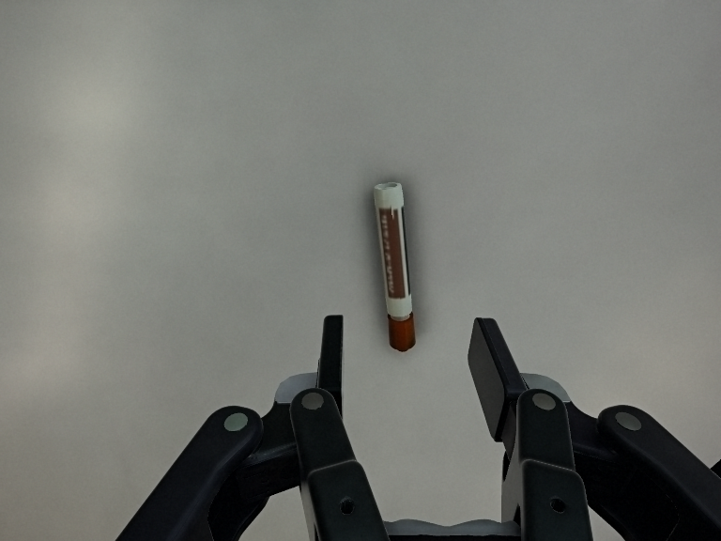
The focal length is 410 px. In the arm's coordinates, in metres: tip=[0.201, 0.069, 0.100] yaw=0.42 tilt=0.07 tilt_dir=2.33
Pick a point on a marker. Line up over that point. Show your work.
Marker: pixel (402, 309)
Going straight down, the gripper lands at: (392, 232)
Error right in the image ≈ 0.009 m
Error up in the image ≈ -0.054 m
Image right, in the arm's axes = (cos(yaw), sin(yaw)) = (cos(0.42), sin(0.42)) = (0.913, 0.408)
Image up, in the arm's axes = (-sin(yaw), cos(yaw)) = (-0.408, 0.913)
Move = error right × image right + error up × image up = 0.009 × (0.913, 0.408) + (-0.054) × (-0.408, 0.913) = (0.030, -0.046) m
Goal = tip + move = (0.201, 0.069) + (0.030, -0.046) = (0.231, 0.023) m
Length of the move = √(0.030² + (-0.046)²) = 0.055 m
Lined up already (within 0.02 m)? 0.055 ≥ 0.02, so no
